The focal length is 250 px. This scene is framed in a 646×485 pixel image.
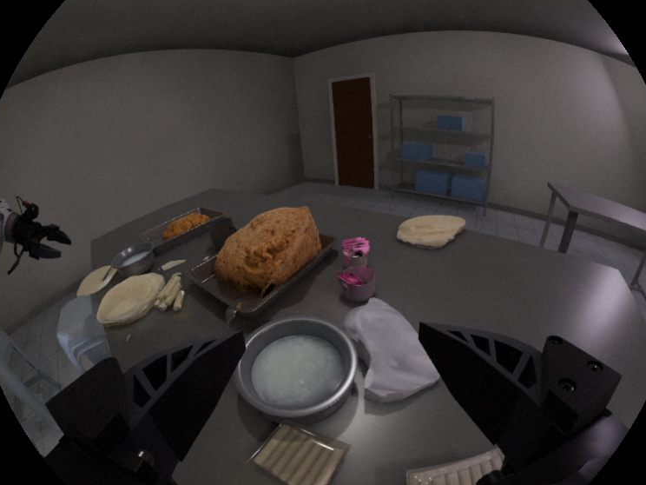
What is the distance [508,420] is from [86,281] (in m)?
1.170

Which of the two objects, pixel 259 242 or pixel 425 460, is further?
pixel 259 242

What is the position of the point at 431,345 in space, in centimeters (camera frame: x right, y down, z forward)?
(4.9, 4.7, 9.8)

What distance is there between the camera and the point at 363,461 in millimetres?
227

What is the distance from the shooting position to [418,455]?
0.722ft

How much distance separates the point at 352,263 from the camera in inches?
24.47

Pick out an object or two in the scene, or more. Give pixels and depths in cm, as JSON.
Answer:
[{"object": "round dough sheets", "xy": [130, 289], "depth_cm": 54.5}]

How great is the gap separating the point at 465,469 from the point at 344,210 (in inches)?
38.15

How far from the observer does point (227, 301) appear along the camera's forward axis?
48.8cm

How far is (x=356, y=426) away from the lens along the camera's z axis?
27.8cm

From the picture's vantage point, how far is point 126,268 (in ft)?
2.057

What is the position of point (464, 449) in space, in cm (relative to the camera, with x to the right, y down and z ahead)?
(19.2, 28.2, 20.8)

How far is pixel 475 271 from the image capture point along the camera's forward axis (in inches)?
22.35

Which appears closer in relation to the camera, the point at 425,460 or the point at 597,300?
the point at 425,460

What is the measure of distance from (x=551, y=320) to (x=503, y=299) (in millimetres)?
139

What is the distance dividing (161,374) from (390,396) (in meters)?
0.324

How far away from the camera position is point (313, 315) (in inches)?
19.67
